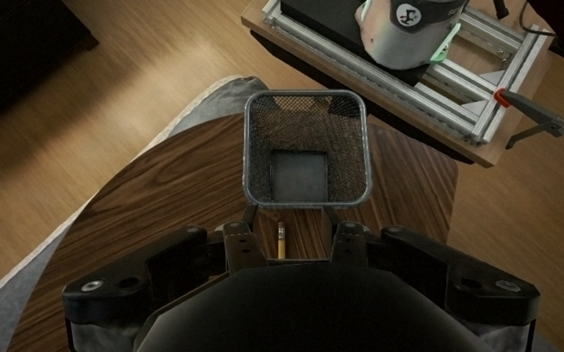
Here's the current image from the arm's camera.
Give an estimate of the distance between the yellow pencil near (282, 228) and the spot at (163, 214).
1. 11.0 inches
2. 5.3 inches
Answer: 2. 5.3 inches
Of the two, the yellow pencil near (282, 228) and the spot at (457, 147), which one is farther back?
1. the yellow pencil near (282, 228)
2. the spot at (457, 147)
Answer: 2. the spot at (457, 147)
How far apart, point to point, are the grey mesh penholder near (300, 173) and the spot at (369, 119)?
1. 80.3 inches
2. 44.9 inches
Answer: 2. 44.9 inches
